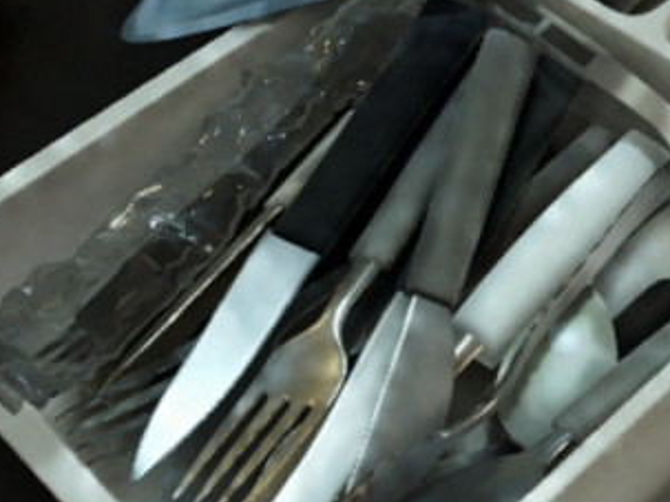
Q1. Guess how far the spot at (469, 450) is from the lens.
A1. 34.4 cm

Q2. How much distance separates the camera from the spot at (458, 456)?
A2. 33.5 cm

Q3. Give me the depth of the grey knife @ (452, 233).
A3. 35.3 cm

